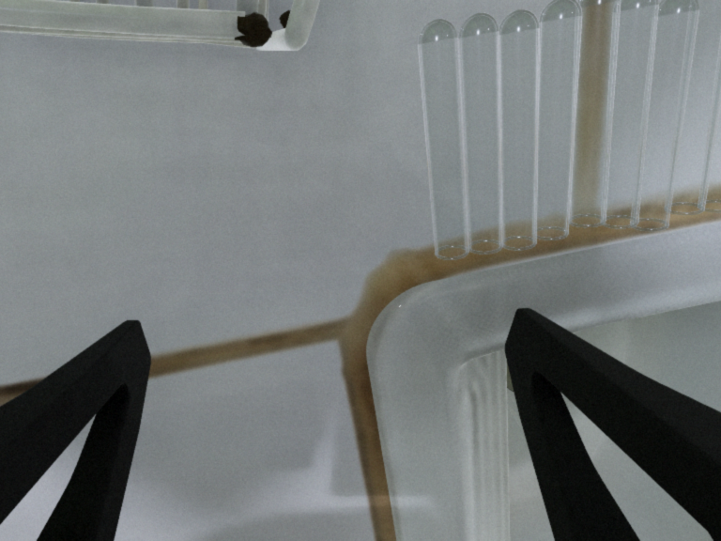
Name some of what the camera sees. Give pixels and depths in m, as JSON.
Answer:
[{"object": "clear glass tube", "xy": [448, 206], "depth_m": 0.154}]

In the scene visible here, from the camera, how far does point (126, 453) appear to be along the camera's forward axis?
0.101m

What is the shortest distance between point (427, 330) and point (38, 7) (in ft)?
0.487

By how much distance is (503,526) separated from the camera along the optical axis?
28.9cm

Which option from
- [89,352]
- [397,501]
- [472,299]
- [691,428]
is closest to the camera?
[691,428]

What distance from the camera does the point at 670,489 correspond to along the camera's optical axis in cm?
7.0

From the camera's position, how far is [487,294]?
0.588 ft

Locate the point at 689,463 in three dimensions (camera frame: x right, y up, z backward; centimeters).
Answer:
(4.3, -2.5, -6.6)

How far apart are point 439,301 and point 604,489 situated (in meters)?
0.087

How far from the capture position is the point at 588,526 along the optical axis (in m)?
0.094

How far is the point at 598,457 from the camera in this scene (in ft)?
1.875

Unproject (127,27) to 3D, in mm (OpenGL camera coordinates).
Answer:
(-35, 36, -68)

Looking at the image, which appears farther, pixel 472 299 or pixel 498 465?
pixel 498 465

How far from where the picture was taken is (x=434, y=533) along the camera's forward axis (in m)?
0.227

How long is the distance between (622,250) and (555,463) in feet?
0.363

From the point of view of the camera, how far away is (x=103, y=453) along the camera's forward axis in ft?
0.314

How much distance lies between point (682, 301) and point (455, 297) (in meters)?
0.093

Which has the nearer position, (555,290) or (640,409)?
(640,409)
